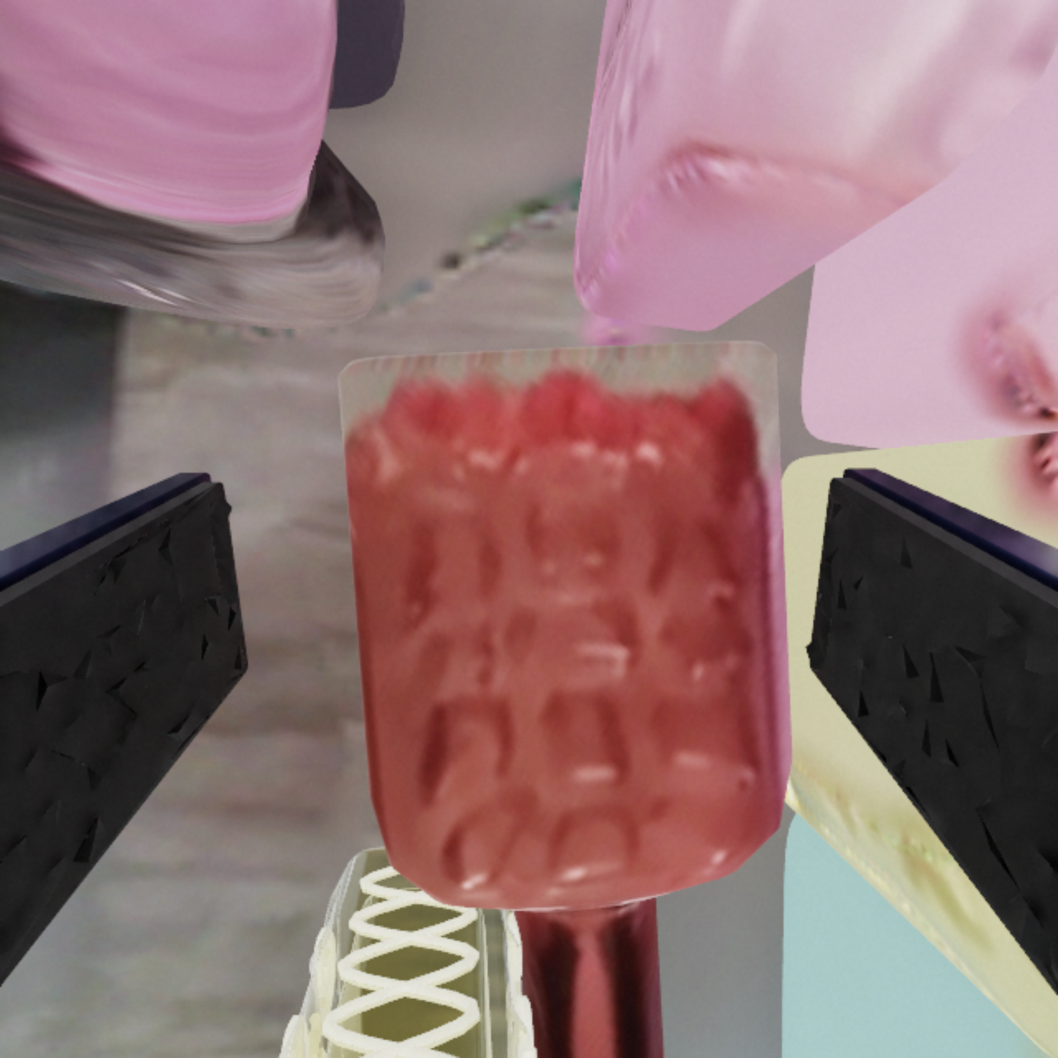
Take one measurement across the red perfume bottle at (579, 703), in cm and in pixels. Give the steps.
Physical size ≈ 5.7 cm
Edges: (363, 713), (789, 694)
Size in pixels = √((789 − 363)² + (713 − 694)²) = 426 px
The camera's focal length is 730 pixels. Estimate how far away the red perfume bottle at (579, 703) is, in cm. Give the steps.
Depth = focal length × physical size ÷ size in pixels = 730 × 5.7 ÷ 426 = 9.8 cm
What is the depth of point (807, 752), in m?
0.111
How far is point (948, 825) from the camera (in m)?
0.062
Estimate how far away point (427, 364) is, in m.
0.092
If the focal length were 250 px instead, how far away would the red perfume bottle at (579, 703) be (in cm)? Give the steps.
Depth = focal length × physical size ÷ size in pixels = 250 × 5.7 ÷ 426 = 3.3 cm
